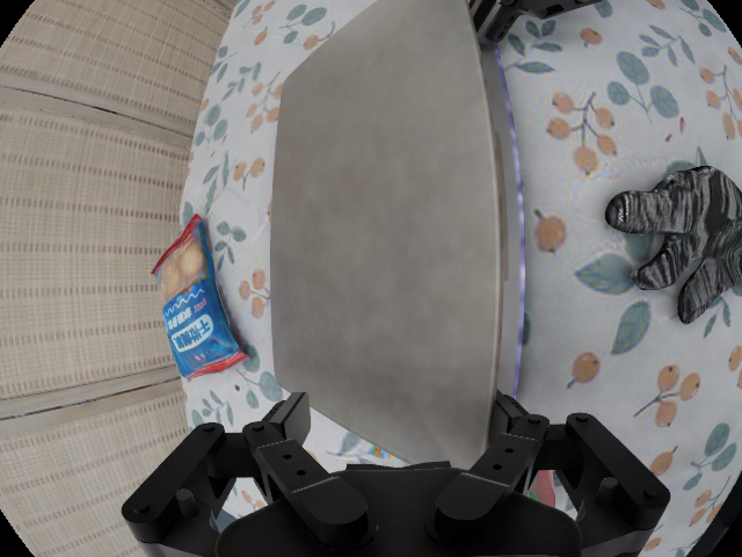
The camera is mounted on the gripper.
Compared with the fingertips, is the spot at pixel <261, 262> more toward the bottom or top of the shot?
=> The spot at pixel <261, 262> is closer to the top edge than the fingertips.
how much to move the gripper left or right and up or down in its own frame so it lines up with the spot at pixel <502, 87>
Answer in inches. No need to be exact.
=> The in-plane displacement from the gripper axis to the spot at pixel <502, 87> amounts to 3 in to the right and 8 in up.
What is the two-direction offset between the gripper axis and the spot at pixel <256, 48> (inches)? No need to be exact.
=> The gripper should go 7 in to the left and 15 in up.
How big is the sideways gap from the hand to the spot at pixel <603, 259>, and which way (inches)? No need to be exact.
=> Approximately 6 in to the right.
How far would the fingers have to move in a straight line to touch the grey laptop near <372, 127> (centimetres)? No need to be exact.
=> It's 15 cm.
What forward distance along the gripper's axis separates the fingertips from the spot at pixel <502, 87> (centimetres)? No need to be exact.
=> Something like 5 cm.
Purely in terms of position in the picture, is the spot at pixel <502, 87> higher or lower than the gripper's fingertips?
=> In the picture, the spot at pixel <502, 87> appears higher than the gripper's fingertips.
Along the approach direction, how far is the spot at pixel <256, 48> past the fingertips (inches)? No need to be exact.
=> The spot at pixel <256, 48> is 6 in ahead.
